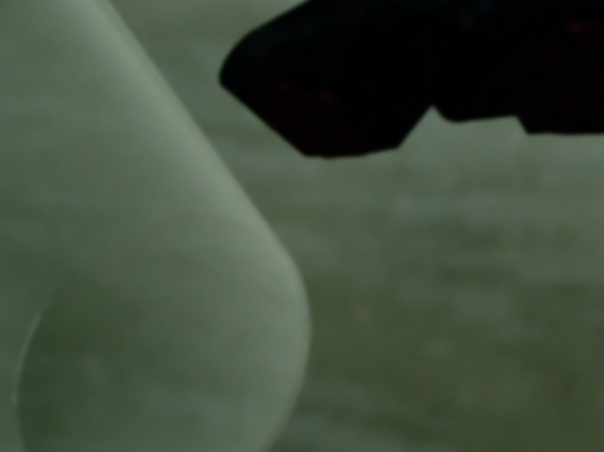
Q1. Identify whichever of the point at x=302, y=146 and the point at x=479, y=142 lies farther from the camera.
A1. The point at x=479, y=142

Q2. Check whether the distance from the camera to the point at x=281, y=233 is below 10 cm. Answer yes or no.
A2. No

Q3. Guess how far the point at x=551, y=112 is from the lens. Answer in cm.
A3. 10.6 cm

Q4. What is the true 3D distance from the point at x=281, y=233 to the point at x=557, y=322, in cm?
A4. 14.6 cm

